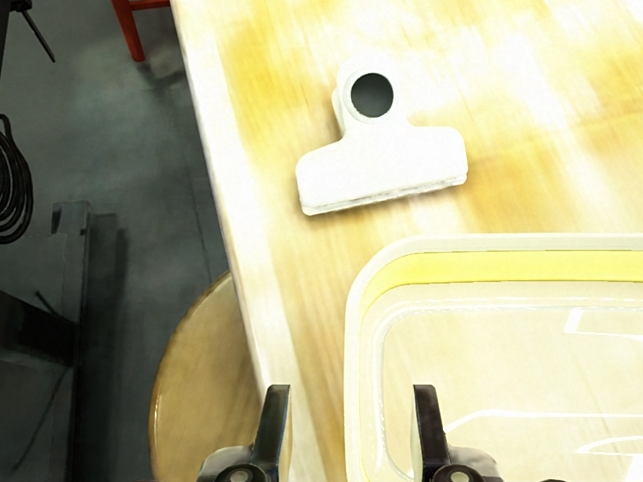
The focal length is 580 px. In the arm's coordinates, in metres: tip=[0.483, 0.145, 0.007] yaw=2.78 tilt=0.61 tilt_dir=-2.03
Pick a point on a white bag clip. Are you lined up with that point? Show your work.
White bag clip: at (344, 182)
Where the gripper would land if lowered vertically: (337, 420)
Gap right in the picture ≈ 0.001 m
Gap up in the picture ≈ 0.108 m
Picture right, in the arm's axes = (cos(yaw), sin(yaw)) = (cos(2.78), sin(2.78)) = (-0.935, 0.354)
Picture up, in the arm's axes = (-sin(yaw), cos(yaw)) = (-0.354, -0.935)
Move = gap right × picture right + gap up × picture up = 0.001 × (-0.935, 0.354) + 0.108 × (-0.354, -0.935) = (-0.039, -0.101) m
Goal = tip + move = (0.483, 0.145) + (-0.039, -0.101) = (0.444, 0.044) m
Length of the move = √((-0.039)² + (-0.101)²) = 0.108 m
Lined up (within 0.02 m)? 0.108 ≥ 0.02, so no
